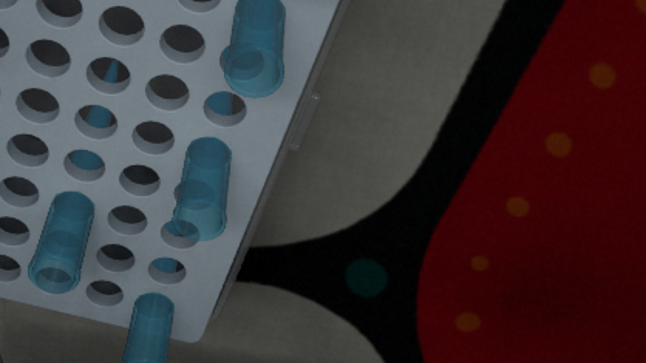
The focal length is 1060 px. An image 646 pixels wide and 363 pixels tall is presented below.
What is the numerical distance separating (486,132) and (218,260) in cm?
8.7

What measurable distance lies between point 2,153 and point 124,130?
0.024 meters

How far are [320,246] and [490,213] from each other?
47 mm

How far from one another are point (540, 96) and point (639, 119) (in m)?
0.026

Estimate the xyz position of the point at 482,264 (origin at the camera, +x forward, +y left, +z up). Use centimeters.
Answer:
(29.4, -4.4, -2.3)

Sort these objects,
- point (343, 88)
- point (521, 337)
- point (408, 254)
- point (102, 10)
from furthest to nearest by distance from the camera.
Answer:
point (521, 337), point (408, 254), point (343, 88), point (102, 10)

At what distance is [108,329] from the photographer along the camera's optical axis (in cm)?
31.1

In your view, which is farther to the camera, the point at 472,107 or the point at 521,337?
the point at 521,337

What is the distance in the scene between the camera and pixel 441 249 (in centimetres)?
29.0

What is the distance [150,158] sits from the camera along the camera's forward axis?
0.196m

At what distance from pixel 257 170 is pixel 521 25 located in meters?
0.084

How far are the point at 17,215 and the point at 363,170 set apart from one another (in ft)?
0.323

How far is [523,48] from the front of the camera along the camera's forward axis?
0.823ft

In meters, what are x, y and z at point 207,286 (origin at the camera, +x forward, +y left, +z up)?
(0.216, 0.024, -0.022)

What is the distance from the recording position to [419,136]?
267 mm

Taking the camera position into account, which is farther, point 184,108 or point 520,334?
point 520,334

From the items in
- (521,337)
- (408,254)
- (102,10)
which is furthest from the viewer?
(521,337)

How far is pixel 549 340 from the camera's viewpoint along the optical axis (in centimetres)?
31.3

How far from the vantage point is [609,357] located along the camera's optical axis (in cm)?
31.7

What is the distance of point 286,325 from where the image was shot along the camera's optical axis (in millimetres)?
309

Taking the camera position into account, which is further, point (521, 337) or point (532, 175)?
point (521, 337)

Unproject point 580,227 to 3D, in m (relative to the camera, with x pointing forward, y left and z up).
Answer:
(0.285, -0.069, -0.012)

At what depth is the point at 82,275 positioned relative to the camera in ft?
0.704
